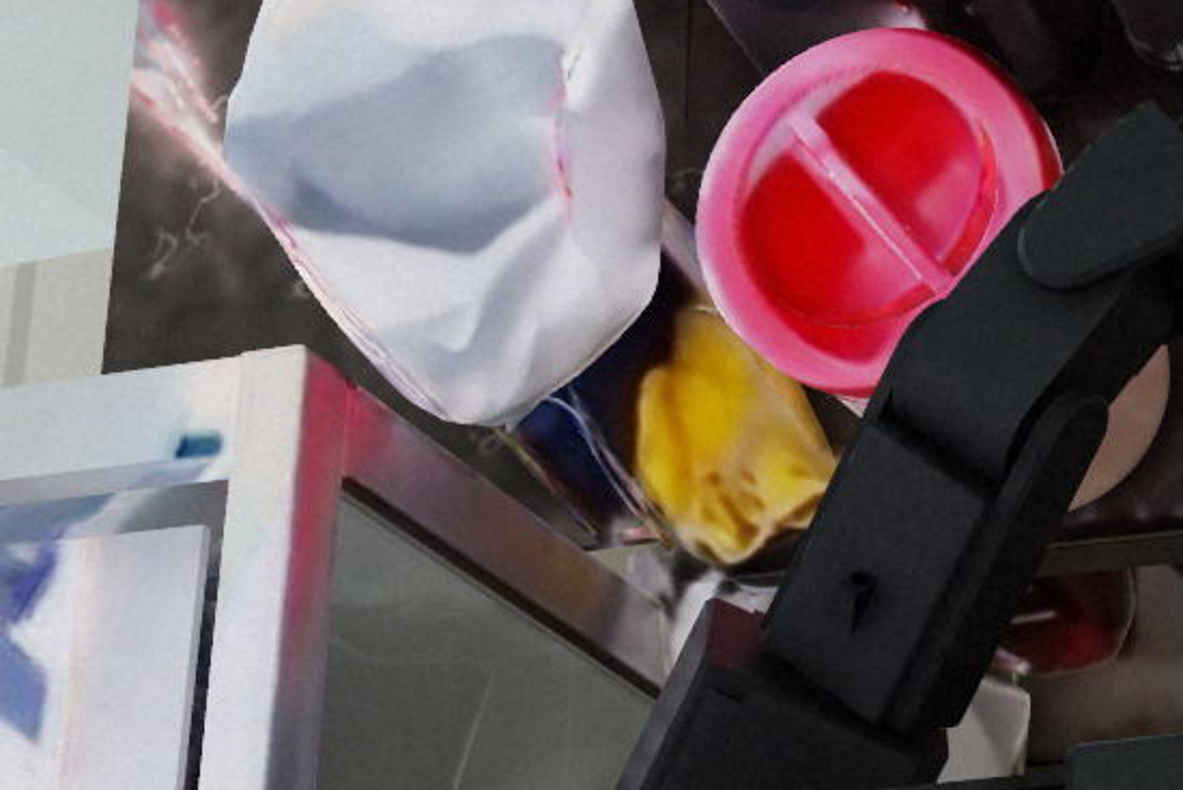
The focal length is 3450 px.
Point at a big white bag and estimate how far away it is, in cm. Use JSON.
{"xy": [534, 201], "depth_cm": 167.0}
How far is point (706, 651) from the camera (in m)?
1.327
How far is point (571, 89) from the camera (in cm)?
168.1
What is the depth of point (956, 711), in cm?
134.3
